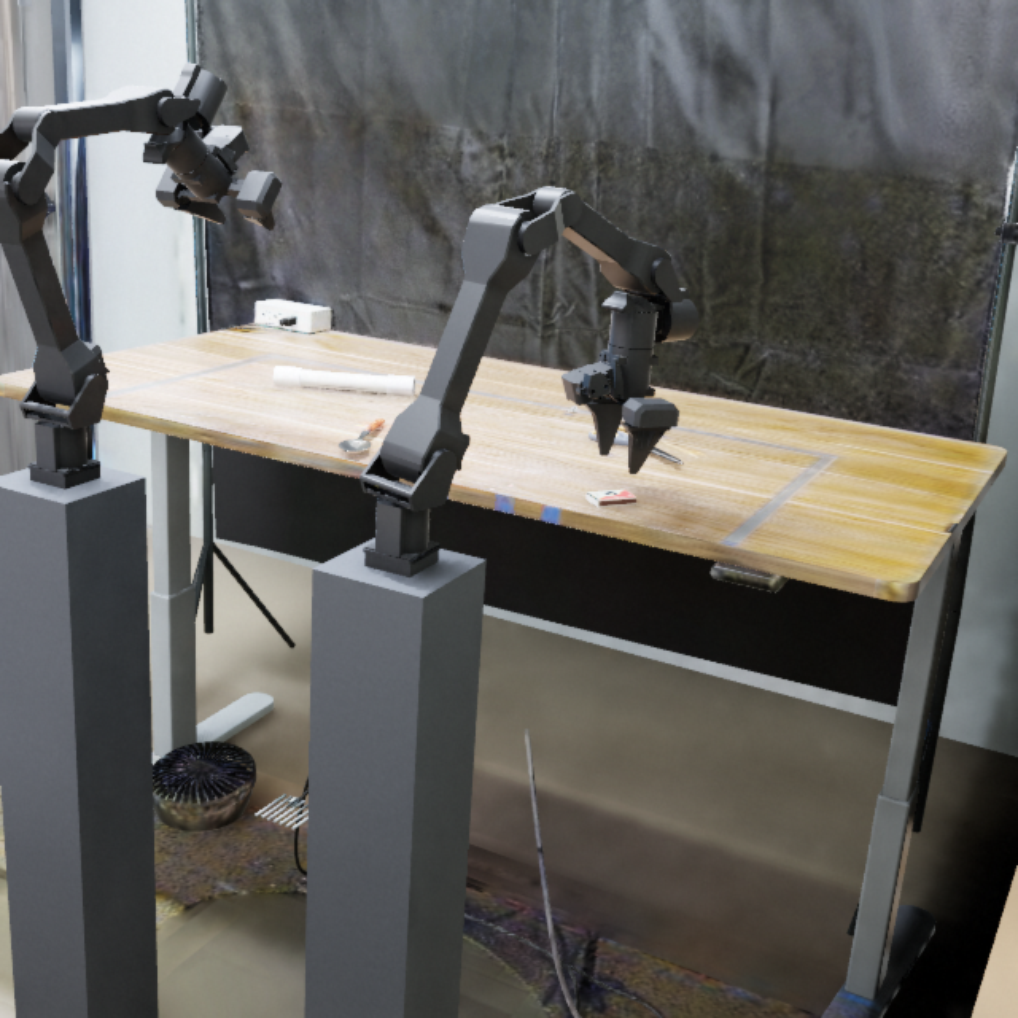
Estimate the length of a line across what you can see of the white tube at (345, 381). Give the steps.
Real span ≈ 23.5 cm
Opposite edges: (273, 375), (415, 387)
Apparent span = sqrt((415 - 273)^2 + (387 - 375)^2) = 143 px
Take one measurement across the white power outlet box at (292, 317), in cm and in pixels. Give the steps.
Real span ≈ 15.6 cm
Opposite edges: (254, 311), (330, 324)
Apparent span = sqrt((330 - 254)^2 + (324 - 311)^2) = 77 px
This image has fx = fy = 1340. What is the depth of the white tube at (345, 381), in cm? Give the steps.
Distance = focal length * real span / apparent span = 1340 * 23.5 / 143 = 220.2 cm
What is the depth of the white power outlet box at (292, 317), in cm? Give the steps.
Distance = focal length * real span / apparent span = 1340 * 15.6 / 77 = 271.5 cm
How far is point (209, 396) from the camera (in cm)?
213.1
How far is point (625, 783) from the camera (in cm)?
278.5
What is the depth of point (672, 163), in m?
2.312
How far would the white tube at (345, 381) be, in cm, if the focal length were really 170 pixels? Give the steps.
Distance = focal length * real span / apparent span = 170 * 23.5 / 143 = 27.9 cm
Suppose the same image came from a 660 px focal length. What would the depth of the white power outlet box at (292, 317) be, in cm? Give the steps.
Distance = focal length * real span / apparent span = 660 * 15.6 / 77 = 133.7 cm
